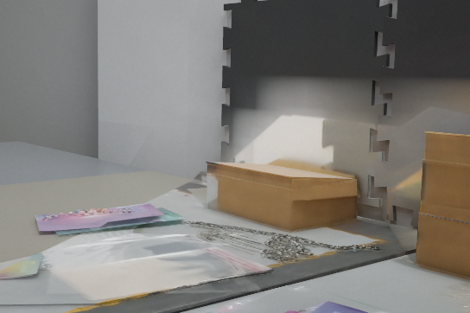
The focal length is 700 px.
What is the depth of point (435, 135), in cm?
66.7
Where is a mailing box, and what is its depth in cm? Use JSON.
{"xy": [260, 200], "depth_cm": 86.7}
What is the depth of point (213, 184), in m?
0.938
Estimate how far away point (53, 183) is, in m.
1.143
